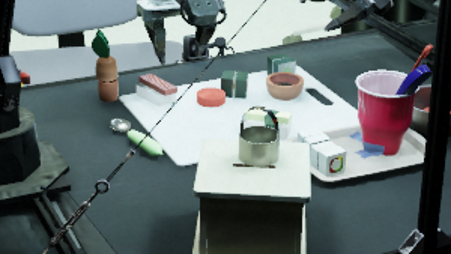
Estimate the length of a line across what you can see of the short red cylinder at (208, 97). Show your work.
Actual size: about 4.9 cm
Edge pixels: (196, 97), (225, 97)
Size in the image = 225 - 196 = 29 px
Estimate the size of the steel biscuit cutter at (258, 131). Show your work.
Actual size: about 8.2 cm
Edge pixels: (258, 105), (258, 166)
Size in the image = 166 - 105 = 61 px
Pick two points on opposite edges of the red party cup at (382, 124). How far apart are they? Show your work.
Actual size: about 14.0 cm
Edge pixels: (378, 156), (389, 70)
Size in the image = sqrt((389 - 378)^2 + (156 - 70)^2) = 87 px
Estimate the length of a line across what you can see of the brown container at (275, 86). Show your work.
Actual size: about 6.6 cm
Edge pixels: (266, 86), (303, 86)
Size in the image = 303 - 266 = 37 px
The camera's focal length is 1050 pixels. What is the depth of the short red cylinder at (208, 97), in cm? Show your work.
Distance from the camera = focal length * actual size / size in the image = 1050 * 4.9 / 29 = 177.4 cm
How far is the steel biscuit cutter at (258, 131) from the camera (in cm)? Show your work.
Distance from the camera = focal length * actual size / size in the image = 1050 * 8.2 / 61 = 141.1 cm
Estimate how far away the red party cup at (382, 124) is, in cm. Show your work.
Distance from the camera = focal length * actual size / size in the image = 1050 * 14.0 / 87 = 169.0 cm
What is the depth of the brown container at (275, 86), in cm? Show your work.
Distance from the camera = focal length * actual size / size in the image = 1050 * 6.6 / 37 = 187.3 cm
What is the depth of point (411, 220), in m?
1.49
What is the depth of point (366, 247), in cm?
142.4
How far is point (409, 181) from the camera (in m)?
1.60
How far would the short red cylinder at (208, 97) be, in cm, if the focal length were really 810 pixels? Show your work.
Distance from the camera = focal length * actual size / size in the image = 810 * 4.9 / 29 = 136.9 cm
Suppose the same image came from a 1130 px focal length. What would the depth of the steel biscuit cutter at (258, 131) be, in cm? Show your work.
Distance from the camera = focal length * actual size / size in the image = 1130 * 8.2 / 61 = 151.9 cm
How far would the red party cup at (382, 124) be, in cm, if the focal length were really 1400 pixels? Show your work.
Distance from the camera = focal length * actual size / size in the image = 1400 * 14.0 / 87 = 225.3 cm
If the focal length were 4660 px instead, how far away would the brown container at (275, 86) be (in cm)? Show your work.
Distance from the camera = focal length * actual size / size in the image = 4660 * 6.6 / 37 = 831.2 cm
